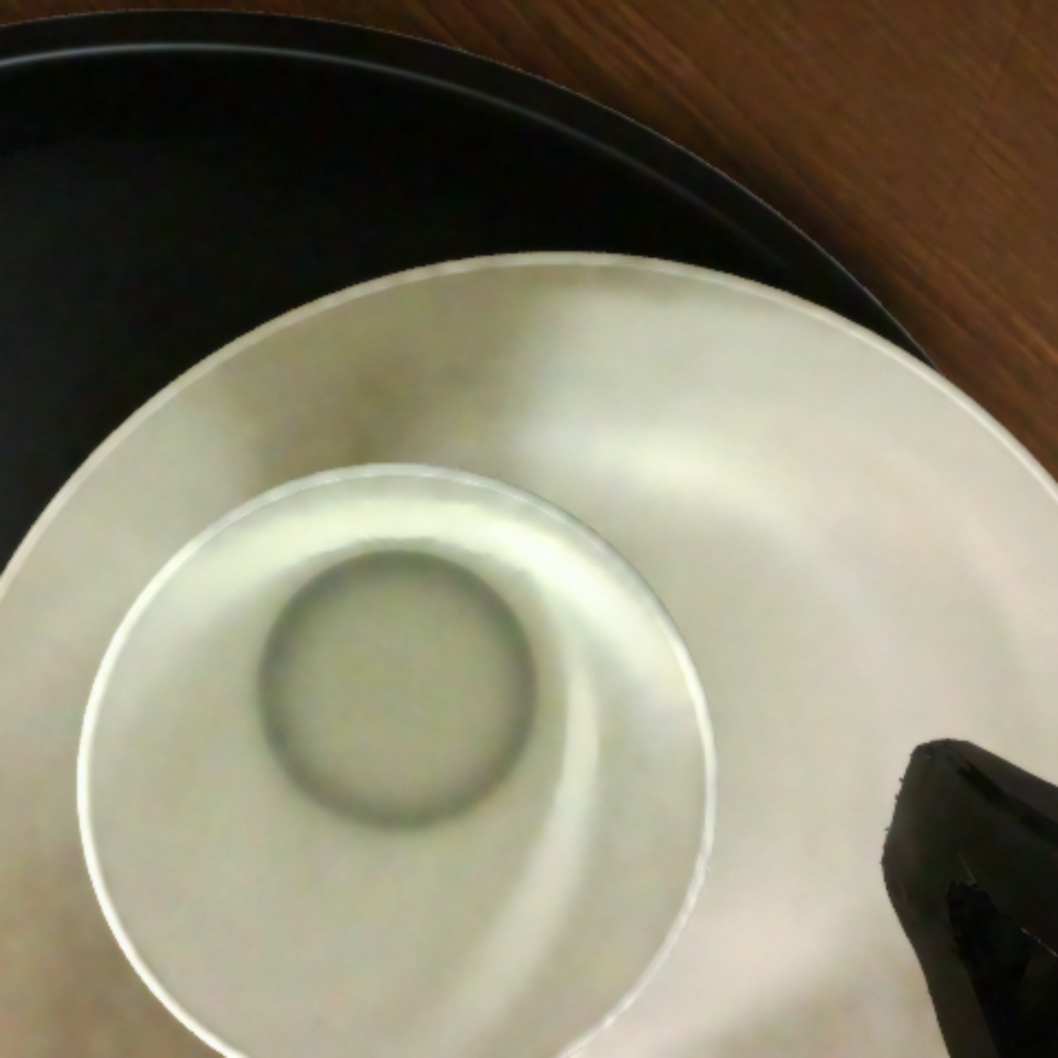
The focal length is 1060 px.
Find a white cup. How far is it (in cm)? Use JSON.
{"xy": [300, 796], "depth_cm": 20.2}
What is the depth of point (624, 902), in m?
0.138
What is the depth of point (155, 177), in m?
0.215
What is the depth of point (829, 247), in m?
0.219
